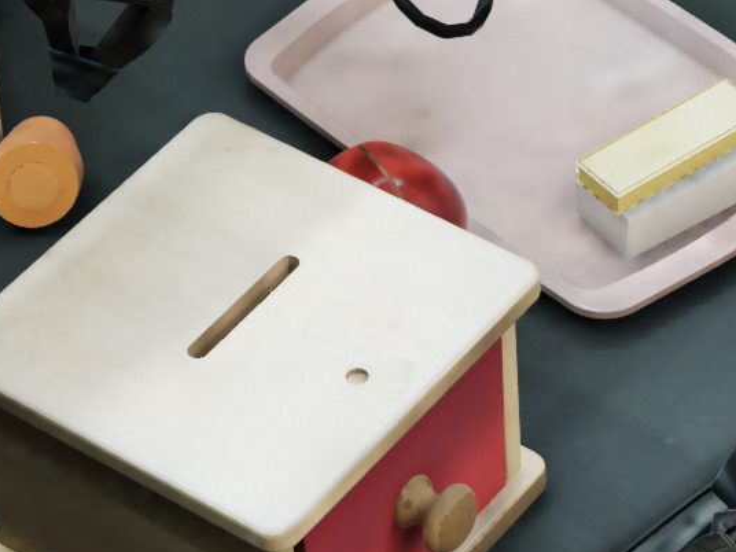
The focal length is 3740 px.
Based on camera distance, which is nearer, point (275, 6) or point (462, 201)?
point (462, 201)

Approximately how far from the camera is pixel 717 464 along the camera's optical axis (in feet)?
4.465

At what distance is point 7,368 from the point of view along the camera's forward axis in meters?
1.258

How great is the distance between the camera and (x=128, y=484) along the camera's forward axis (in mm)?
1253

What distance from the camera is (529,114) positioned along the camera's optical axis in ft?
4.912

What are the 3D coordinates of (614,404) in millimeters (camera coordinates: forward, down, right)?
(1385, 48, 91)

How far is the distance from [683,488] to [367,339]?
15.9cm

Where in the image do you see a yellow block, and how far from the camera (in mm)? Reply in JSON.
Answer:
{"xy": [707, 139], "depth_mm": 1432}

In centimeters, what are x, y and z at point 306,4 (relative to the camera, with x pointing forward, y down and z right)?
(153.8, -11.1, -2.5)

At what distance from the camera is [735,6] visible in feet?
5.061

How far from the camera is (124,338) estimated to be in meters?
1.265

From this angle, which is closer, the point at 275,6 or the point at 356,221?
the point at 356,221

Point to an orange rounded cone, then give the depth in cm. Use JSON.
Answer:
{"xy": [28, 166], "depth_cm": 145.2}

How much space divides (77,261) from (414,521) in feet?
0.482

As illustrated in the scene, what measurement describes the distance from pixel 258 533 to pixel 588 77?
372 millimetres

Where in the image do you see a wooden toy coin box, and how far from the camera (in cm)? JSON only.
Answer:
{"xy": [313, 495], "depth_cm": 121.0}

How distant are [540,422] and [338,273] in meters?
0.135

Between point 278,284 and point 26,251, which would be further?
point 26,251

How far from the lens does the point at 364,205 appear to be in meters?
1.306

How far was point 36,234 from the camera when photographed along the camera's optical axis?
4.809 ft
